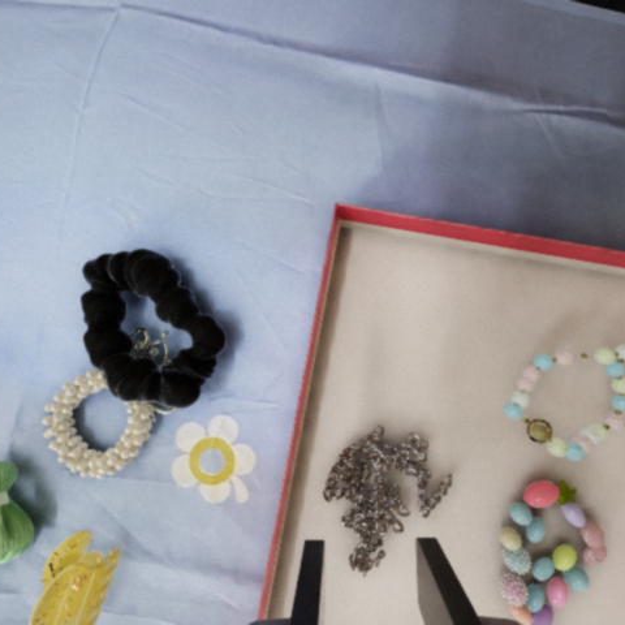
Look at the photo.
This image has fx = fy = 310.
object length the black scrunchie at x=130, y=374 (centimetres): 9
